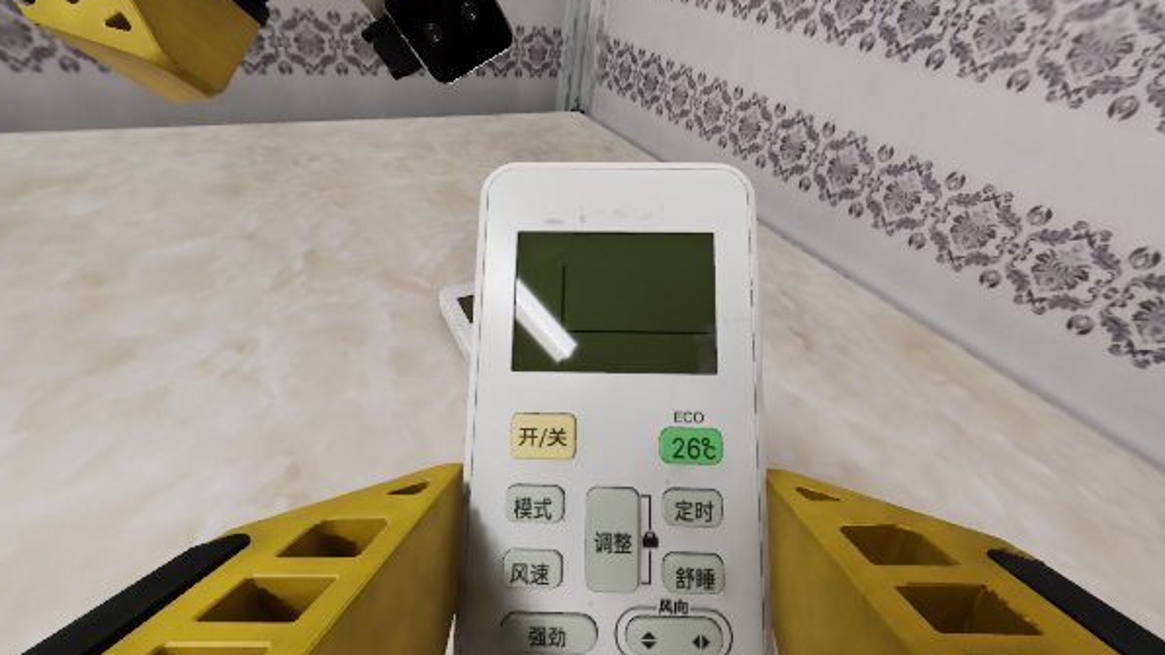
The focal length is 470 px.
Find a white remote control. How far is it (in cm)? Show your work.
Location: (624, 399)
Edges: (461, 504), (765, 504)
Size in pixels = 765 − 461 = 304 px
Actual size ≈ 5.3 cm
Distance from the camera = focal length × actual size / size in pixels = 470 × 5.3 / 304 = 8.2 cm
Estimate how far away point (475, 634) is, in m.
0.078
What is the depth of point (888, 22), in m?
0.392
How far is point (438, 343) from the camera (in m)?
0.284
